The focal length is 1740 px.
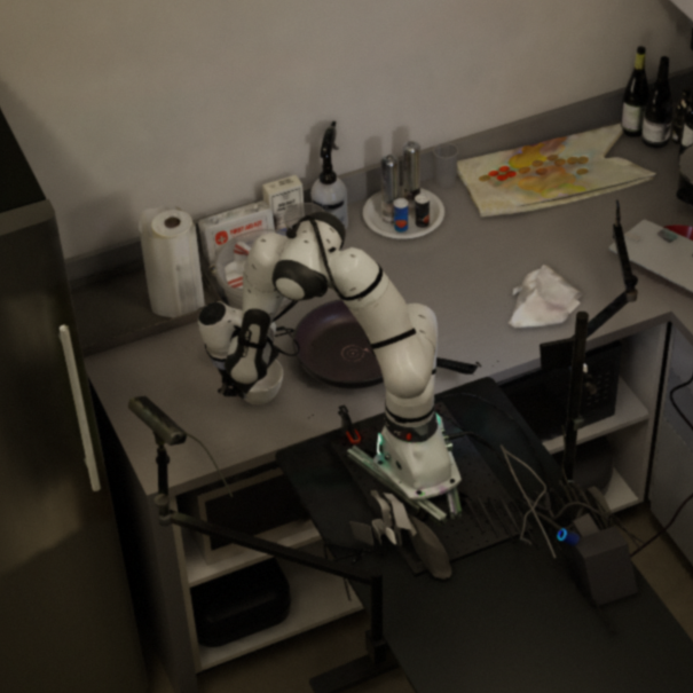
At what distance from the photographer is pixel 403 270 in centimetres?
474.3

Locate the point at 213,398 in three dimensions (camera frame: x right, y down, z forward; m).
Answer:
(-0.338, 0.131, 4.419)

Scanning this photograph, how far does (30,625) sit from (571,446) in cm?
144.7

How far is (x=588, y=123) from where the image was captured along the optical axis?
5152 millimetres

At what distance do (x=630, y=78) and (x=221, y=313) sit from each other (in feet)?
5.348

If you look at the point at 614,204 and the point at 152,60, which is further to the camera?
the point at 614,204

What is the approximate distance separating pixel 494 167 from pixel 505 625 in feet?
5.397

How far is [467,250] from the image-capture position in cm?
479.5

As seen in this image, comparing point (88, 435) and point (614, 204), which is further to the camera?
point (614, 204)

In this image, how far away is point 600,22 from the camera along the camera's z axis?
4.939 metres

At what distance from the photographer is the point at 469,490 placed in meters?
4.098

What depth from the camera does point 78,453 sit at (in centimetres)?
407.8

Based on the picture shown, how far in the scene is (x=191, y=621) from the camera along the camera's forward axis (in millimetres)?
4621

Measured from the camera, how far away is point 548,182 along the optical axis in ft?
16.331

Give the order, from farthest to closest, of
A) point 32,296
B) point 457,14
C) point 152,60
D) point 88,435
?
point 457,14
point 152,60
point 88,435
point 32,296

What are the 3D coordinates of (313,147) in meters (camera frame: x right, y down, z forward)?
(-0.092, -0.549, 4.786)

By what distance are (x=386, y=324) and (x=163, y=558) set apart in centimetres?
98.9
